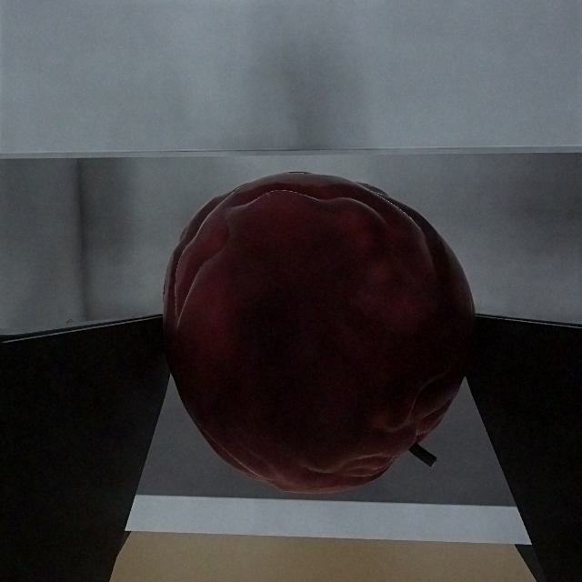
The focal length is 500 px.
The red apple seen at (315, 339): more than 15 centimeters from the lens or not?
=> nope
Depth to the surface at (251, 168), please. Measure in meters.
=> I'd estimate 0.322 meters.
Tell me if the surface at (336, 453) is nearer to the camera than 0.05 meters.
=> nope
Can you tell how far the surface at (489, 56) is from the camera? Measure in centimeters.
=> Its depth is about 14.9 centimeters.
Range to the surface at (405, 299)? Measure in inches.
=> Somewhere near 3.5 inches.
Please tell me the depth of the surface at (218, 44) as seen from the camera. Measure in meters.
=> Depth: 0.152 meters.
